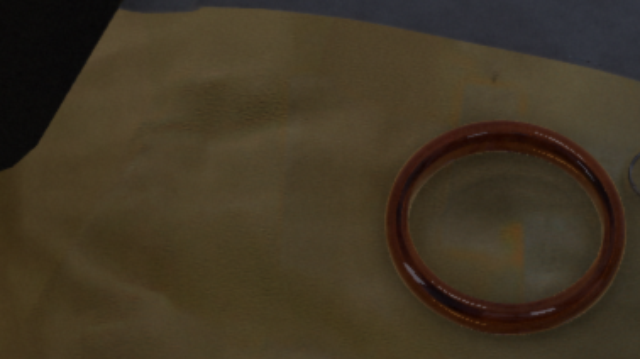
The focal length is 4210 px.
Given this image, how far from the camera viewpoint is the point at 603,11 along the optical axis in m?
0.927

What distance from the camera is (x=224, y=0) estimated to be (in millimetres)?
915

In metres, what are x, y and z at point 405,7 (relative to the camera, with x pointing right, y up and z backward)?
(0.019, 0.038, -0.925)

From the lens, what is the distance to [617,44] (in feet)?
3.077

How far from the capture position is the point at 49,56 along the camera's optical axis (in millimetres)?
903

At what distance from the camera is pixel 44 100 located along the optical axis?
3.014 ft

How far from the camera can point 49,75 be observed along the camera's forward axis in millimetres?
910

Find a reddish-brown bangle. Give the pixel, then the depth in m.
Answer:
(493,131), 1.316 m

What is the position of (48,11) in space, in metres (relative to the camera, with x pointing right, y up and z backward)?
(-0.057, 0.036, -0.888)

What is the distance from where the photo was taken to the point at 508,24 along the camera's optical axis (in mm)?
931

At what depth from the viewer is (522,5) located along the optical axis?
925mm
